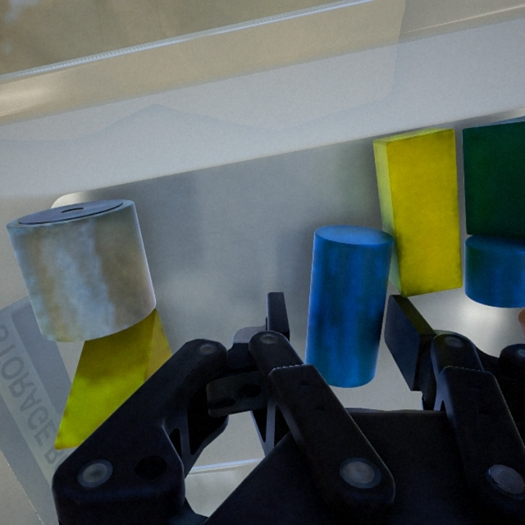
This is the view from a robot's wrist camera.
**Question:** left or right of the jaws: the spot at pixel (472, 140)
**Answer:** right

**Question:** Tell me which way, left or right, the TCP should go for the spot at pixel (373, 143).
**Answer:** right

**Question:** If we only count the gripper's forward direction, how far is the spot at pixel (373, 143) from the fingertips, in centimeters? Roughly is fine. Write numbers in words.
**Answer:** one centimetre

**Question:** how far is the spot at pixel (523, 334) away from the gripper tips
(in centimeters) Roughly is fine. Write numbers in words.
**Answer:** nine centimetres

